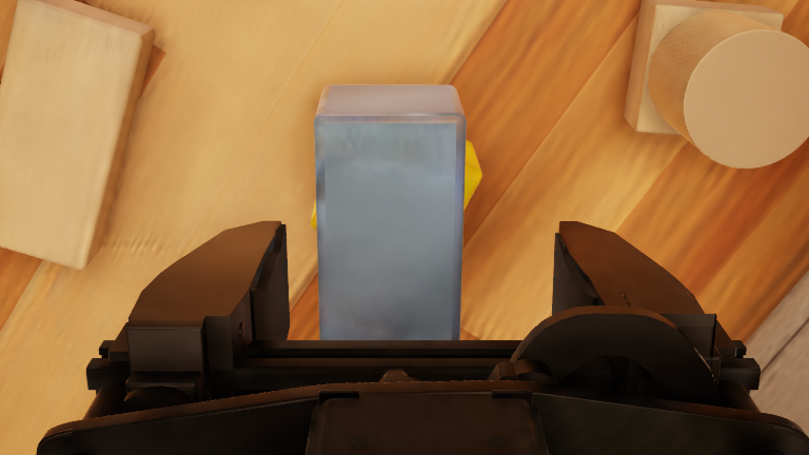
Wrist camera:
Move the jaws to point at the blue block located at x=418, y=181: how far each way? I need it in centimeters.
Left by 0.0 cm and up by 1.6 cm.
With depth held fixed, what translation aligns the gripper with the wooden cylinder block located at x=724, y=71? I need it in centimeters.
Right by 6.2 cm and up by 3.5 cm.
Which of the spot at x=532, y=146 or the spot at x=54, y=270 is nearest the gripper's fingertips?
The spot at x=532, y=146.
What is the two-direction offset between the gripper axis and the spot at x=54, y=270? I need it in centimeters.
Left by 9.6 cm and down by 2.6 cm.
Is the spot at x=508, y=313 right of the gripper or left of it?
Right.
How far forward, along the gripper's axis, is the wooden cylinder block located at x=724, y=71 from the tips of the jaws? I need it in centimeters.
About 2.3 cm.
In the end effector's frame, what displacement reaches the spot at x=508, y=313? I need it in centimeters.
Right by 2.5 cm, down by 4.0 cm and forward by 6.7 cm.
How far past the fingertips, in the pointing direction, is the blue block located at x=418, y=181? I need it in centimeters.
About 0.7 cm.
